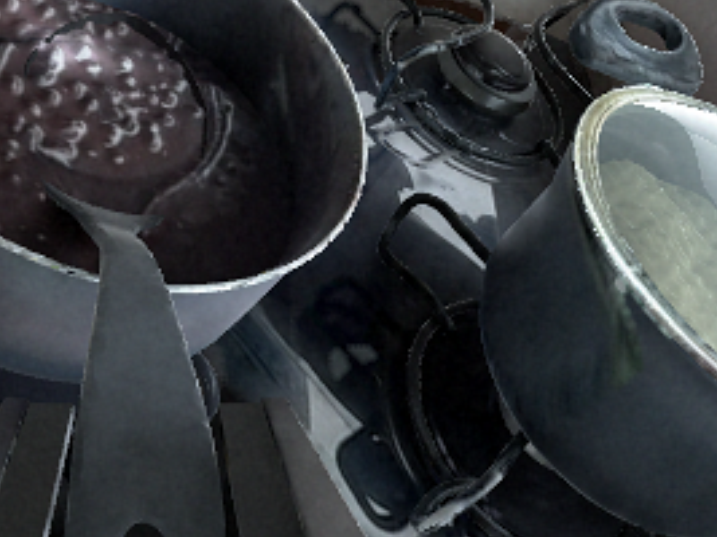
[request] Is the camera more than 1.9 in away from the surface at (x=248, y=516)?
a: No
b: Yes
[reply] b
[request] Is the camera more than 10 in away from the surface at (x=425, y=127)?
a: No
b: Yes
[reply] b
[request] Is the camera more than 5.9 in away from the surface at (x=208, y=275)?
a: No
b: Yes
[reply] b
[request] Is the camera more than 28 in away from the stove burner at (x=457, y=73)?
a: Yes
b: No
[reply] b
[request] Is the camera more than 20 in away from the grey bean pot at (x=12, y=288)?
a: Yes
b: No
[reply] b
